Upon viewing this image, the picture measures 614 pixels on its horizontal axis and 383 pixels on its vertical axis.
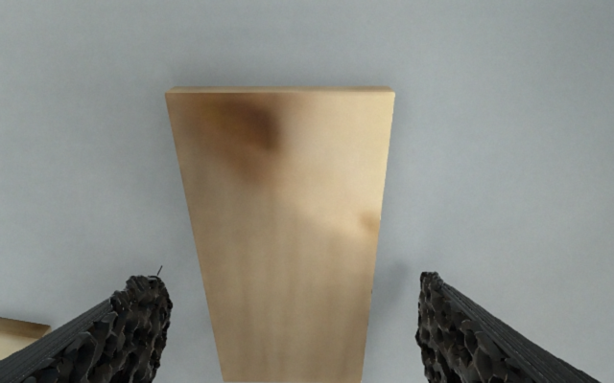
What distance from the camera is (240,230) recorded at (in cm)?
8.7

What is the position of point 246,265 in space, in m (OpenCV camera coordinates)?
(-0.016, 0.020, 0.093)

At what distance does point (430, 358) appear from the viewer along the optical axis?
0.271 feet

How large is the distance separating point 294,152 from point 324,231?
2.2cm

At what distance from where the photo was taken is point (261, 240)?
89 mm

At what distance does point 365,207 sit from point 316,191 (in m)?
0.013

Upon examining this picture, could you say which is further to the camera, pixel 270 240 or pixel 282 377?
pixel 282 377

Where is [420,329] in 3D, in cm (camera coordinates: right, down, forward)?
(2.9, 3.5, 8.9)

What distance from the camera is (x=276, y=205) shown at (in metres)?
0.083

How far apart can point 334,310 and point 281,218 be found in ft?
0.114

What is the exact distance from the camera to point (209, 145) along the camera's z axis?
7.6 centimetres

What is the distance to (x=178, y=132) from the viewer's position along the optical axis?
0.245 ft

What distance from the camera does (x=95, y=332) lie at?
6.4cm

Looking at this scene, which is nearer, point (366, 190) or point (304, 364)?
point (366, 190)

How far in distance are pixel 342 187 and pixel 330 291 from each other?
3.3 centimetres

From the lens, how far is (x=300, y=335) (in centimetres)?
10.6

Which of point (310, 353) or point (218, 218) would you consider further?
point (310, 353)
